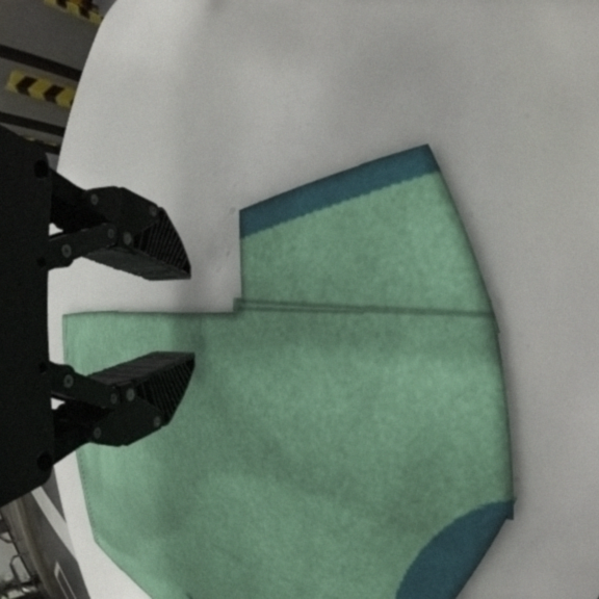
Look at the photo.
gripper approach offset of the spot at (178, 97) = 31 millimeters
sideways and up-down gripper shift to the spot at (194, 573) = left: 11 millimeters / down: 197 millimeters
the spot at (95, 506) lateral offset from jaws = left: 174 millimeters
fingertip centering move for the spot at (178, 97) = left: 27 millimeters / up: 166 millimeters
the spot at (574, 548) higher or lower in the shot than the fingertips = lower
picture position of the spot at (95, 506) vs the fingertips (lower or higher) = lower
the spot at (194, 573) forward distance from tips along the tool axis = 19 millimeters
